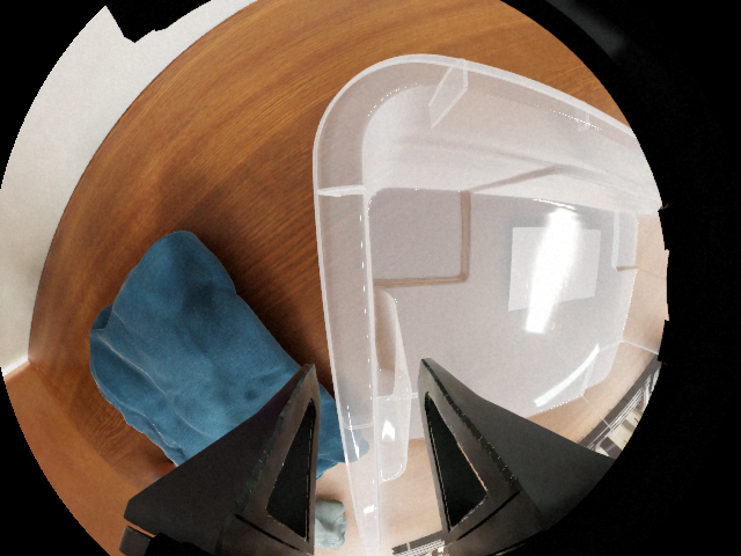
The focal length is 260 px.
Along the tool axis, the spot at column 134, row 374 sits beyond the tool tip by 33 mm.
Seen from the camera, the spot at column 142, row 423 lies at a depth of 140 mm.
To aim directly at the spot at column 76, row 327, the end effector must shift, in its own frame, down.
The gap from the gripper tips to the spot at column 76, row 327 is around 370 mm.
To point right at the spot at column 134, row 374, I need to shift 188 mm to the left and 54 mm down.
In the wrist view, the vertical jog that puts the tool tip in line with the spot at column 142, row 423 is 98 mm down.
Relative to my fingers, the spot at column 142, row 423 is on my left.
